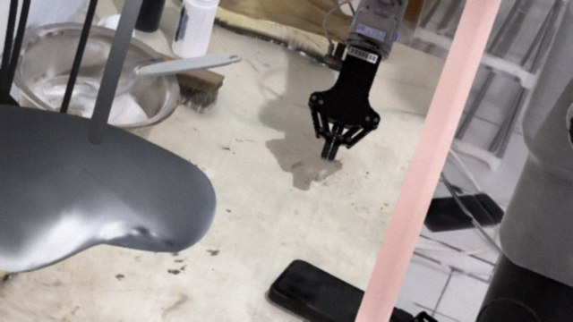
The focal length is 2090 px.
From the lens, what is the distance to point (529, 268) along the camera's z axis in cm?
239.8

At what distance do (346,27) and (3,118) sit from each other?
40.89 inches

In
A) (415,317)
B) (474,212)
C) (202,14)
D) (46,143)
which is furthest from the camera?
(474,212)

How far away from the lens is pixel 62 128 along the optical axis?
187.7 cm

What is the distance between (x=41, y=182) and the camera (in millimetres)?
1838

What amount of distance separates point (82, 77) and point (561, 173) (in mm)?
665

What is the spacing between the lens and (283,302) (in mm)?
2399

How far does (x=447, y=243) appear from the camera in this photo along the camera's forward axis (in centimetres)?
385.8

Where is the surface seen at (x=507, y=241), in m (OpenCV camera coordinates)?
(0.252, 0.092, 2.387)

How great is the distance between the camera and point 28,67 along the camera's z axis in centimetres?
256.8

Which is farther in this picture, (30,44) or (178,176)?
(30,44)

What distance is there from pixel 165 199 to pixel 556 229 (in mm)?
623

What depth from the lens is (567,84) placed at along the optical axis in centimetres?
221.7

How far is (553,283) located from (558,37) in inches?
13.33

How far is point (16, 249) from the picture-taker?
184.2cm

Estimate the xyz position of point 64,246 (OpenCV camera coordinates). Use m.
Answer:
(-0.198, 0.076, 1.863)

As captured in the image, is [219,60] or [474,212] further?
[474,212]

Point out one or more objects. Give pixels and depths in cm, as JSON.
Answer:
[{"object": "grey oval shell", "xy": [45, 167], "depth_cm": 184.8}, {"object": "grey long handled utensil", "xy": [140, 73], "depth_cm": 258.2}]
